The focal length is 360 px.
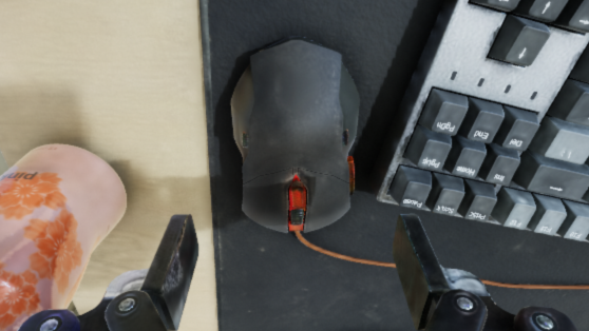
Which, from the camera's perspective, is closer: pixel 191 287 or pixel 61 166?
pixel 61 166

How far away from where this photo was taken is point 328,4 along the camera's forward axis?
6.99 inches

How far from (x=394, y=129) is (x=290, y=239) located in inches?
4.30

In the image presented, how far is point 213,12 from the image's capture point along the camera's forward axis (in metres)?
0.18

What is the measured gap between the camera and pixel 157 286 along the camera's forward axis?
106mm

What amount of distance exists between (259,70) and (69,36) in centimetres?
10.4

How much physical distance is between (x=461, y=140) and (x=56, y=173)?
210mm

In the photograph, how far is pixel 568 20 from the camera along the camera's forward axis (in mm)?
156

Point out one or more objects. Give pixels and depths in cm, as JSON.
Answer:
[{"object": "black computer mouse", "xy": [319, 112], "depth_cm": 16.8}]

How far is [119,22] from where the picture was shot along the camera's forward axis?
7.33 inches

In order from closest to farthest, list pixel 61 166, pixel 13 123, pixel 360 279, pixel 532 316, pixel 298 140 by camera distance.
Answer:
pixel 532 316, pixel 298 140, pixel 61 166, pixel 13 123, pixel 360 279

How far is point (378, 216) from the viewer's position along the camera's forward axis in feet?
0.80

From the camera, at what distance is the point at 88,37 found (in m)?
0.19

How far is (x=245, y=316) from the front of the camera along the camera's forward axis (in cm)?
30.3

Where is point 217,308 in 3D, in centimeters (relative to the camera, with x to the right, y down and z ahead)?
(-6.5, 12.1, 29.8)

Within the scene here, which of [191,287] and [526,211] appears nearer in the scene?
[526,211]

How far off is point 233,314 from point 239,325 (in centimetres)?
1.5

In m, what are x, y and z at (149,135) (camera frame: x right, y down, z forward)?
(-0.088, -0.018, 0.219)
